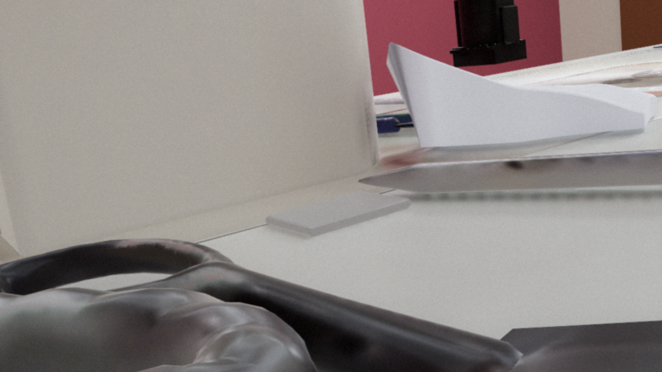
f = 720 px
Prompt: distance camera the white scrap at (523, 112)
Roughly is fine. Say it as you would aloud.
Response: twenty-five centimetres

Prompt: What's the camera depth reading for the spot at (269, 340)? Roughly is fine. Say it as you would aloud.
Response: seven centimetres

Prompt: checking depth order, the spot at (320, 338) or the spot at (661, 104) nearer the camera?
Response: the spot at (320, 338)

